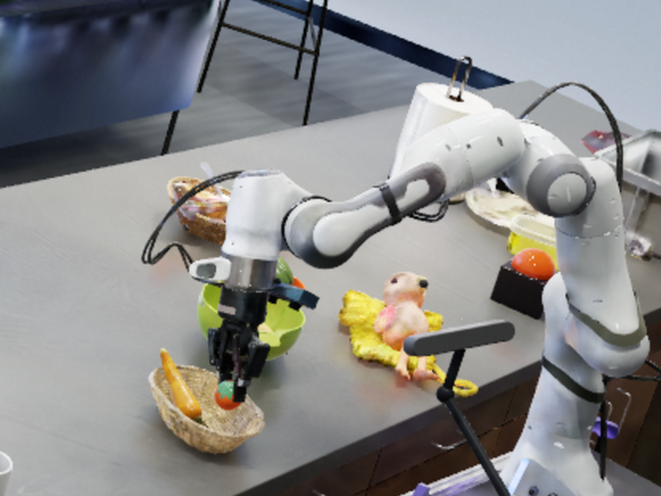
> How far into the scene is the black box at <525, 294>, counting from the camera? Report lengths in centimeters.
about 462 cm
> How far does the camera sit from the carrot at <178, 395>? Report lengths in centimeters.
about 372 cm
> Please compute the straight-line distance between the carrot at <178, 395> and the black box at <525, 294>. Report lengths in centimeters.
about 110 cm
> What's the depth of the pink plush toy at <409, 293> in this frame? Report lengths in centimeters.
about 423 cm
